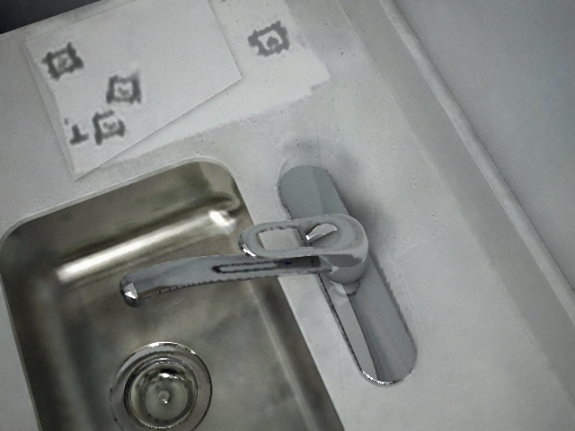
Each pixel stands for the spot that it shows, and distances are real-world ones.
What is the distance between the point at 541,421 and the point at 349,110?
387 millimetres

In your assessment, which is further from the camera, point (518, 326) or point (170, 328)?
point (170, 328)

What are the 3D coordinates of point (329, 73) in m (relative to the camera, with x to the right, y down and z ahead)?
(0.048, -0.165, 0.948)

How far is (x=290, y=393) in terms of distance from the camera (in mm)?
929

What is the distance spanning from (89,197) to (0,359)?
0.641 feet

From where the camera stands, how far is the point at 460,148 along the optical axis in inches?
31.43

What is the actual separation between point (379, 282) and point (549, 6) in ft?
1.07

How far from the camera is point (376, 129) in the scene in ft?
2.99

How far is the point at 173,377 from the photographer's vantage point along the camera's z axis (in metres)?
0.97

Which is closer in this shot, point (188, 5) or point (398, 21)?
point (398, 21)

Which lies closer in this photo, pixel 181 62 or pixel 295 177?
pixel 295 177

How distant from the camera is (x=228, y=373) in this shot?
37.07 inches

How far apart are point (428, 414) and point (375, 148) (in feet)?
0.96

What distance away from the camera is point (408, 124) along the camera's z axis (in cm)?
91.1

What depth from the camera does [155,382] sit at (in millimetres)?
970

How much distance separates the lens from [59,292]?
0.99m

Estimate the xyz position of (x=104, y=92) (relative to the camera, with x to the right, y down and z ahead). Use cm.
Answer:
(-21.1, -14.1, 94.5)
